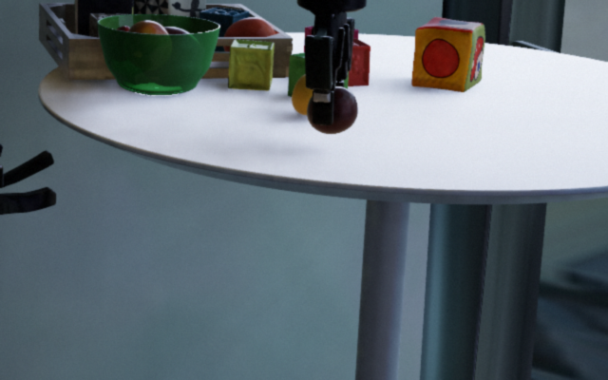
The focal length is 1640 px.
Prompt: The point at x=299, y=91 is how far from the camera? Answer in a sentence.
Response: The distance from the camera to the point at x=299, y=91 is 194 cm.

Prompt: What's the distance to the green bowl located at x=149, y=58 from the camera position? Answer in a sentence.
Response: The camera depth at the green bowl located at x=149, y=58 is 199 cm.

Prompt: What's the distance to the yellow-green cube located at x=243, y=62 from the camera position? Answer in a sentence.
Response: From where the picture was taken, the yellow-green cube located at x=243, y=62 is about 210 cm away.

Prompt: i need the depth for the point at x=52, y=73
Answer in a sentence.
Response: The camera is separated from the point at x=52, y=73 by 214 cm.

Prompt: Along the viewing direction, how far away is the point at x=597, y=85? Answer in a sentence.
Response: The picture puts the point at x=597, y=85 at a depth of 225 cm.

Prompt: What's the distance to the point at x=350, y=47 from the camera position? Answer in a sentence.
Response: The point at x=350, y=47 sits 181 cm from the camera.

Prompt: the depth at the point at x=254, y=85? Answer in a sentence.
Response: Relative to the camera, the point at x=254, y=85 sits at a depth of 210 cm.

